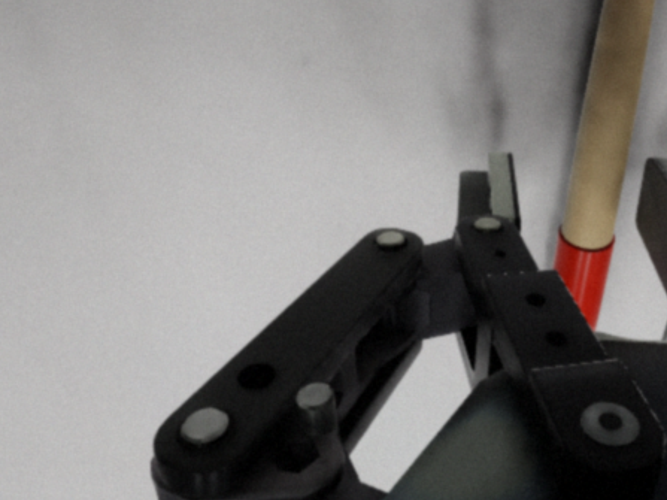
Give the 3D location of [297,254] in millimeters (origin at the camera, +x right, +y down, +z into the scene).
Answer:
(-9, 0, 211)

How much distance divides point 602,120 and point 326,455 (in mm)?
104

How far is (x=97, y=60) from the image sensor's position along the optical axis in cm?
17.9

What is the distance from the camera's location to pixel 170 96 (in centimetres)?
18.2

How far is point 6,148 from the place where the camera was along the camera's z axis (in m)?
0.204

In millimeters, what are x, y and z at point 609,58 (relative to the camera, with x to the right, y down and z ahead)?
(64, -44, 135)

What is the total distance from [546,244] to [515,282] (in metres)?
0.099

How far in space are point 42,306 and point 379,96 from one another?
0.145 m

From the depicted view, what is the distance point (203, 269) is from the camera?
0.732 feet

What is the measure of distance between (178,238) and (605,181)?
0.131 metres

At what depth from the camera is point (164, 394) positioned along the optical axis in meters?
0.272

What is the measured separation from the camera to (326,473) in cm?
8.5

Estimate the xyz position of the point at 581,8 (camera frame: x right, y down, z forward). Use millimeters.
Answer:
(59, -58, 140)

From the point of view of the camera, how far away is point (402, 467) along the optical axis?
0.282m

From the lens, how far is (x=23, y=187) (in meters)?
0.213

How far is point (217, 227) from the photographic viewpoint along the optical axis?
0.210 m

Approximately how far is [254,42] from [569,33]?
79 mm
